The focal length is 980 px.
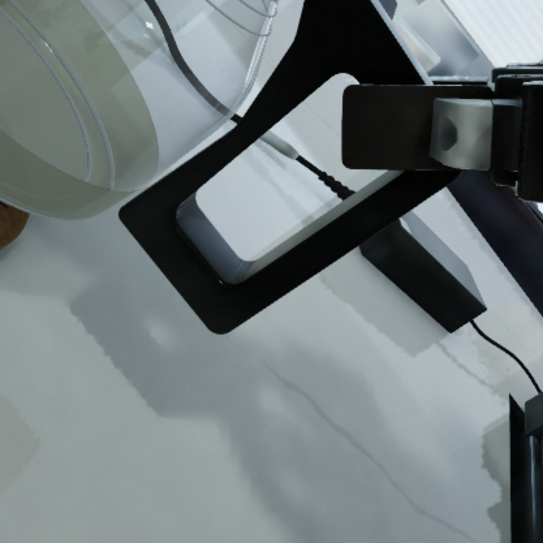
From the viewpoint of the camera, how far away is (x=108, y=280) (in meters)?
0.347

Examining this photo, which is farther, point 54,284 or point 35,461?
point 54,284

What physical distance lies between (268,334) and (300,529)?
0.102m

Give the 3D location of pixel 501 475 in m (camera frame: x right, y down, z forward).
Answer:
(0.139, 0.123, 0.593)

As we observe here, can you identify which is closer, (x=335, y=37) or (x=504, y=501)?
(x=335, y=37)

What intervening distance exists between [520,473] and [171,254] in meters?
0.417

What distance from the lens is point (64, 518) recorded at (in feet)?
0.846

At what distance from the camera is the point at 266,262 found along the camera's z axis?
0.283 meters

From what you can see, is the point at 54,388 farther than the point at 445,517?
No

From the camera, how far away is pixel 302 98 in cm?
26.1

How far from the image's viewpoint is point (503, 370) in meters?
0.756

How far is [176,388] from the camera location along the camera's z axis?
1.121ft

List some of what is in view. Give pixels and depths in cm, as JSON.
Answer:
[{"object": "black power adapter", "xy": [440, 294], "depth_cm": 65.7}]

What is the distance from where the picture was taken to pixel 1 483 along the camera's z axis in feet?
0.810

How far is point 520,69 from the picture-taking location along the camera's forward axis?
0.276m

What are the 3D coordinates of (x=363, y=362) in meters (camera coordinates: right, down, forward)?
(0.048, 0.047, 0.511)

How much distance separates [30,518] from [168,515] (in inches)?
2.25

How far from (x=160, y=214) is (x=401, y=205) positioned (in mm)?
68
